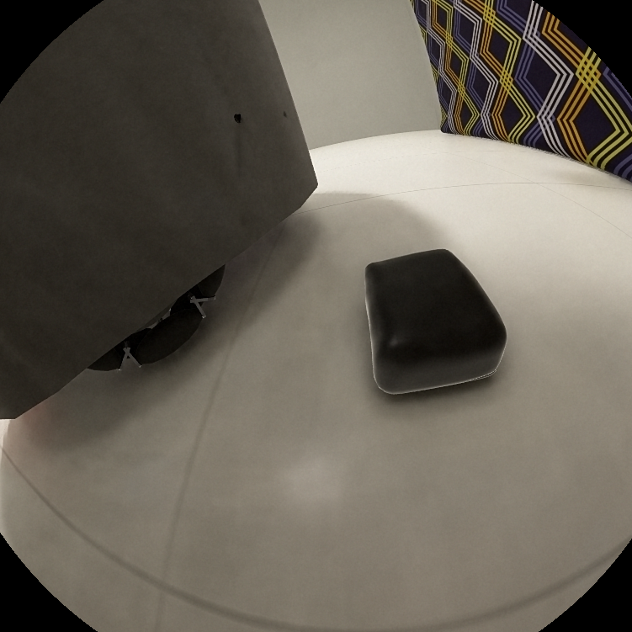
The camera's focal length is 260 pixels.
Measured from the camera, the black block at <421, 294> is 4.1 in away.
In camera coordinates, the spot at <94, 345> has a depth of 4.0 in.
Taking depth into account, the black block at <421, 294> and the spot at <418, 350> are 1.2 in apart.
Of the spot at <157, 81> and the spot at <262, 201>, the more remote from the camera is the spot at <262, 201>.
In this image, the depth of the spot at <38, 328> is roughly 3.1 in.
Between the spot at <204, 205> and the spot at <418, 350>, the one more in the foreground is the spot at <418, 350>.
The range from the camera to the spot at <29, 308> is 2.8 in.
